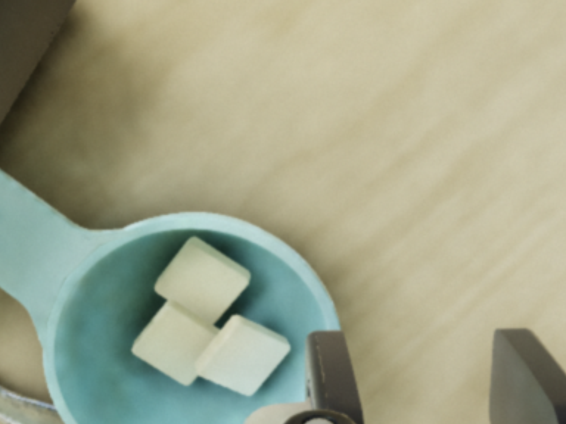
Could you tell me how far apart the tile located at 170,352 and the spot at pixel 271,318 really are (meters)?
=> 0.029 metres.
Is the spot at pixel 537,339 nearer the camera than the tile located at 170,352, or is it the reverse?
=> The spot at pixel 537,339.
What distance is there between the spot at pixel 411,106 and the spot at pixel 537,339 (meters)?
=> 0.077 metres.
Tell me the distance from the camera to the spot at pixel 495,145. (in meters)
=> 0.216 metres.
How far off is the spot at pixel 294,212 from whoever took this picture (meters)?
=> 0.220 metres.
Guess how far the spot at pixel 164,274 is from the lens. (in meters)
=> 0.213 metres.
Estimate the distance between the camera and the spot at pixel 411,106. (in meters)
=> 0.214 metres.
